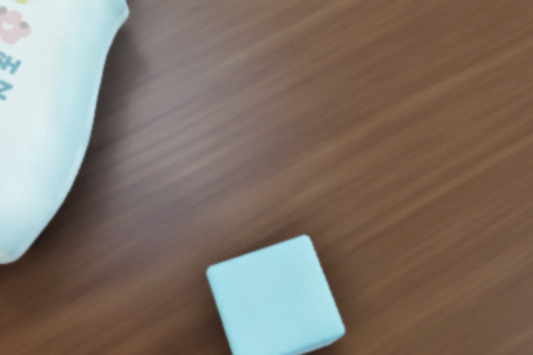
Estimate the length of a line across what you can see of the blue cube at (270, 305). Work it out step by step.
Physical size ≈ 2.3 cm
Edges: (223, 321), (327, 286)
Size in the image = √((327 - 223)² + (321 - 286)²) = 110 px
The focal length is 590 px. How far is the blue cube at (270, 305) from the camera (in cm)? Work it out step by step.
Distance = focal length · physical size / size in the image = 590 · 2.3 / 110 = 12.3 cm
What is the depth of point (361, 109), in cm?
16.1
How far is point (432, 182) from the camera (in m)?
0.155
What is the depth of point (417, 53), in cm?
16.5
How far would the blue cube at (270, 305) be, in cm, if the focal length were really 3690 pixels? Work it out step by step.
Distance = focal length · physical size / size in the image = 3690 · 2.3 / 110 = 77.2 cm
